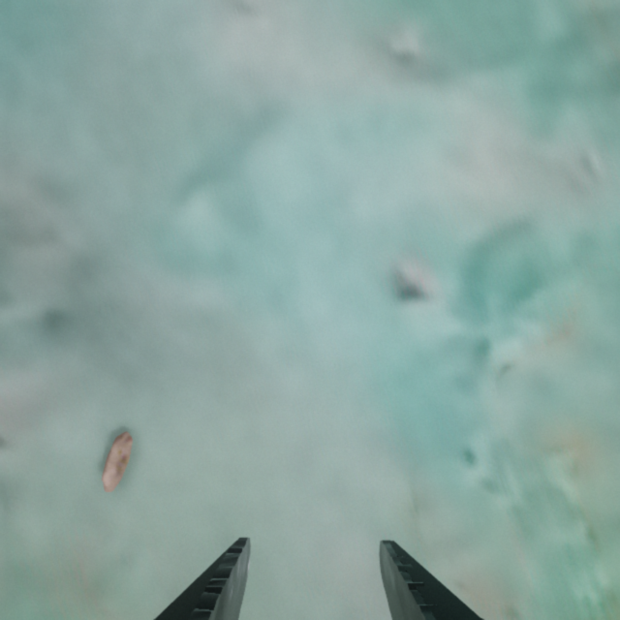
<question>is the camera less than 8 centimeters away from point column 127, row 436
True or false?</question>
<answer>False.</answer>
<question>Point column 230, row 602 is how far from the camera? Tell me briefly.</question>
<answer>5.3 centimeters from the camera.</answer>
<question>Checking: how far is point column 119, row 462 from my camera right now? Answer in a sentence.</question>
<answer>The camera is 10.2 centimeters from point column 119, row 462.</answer>
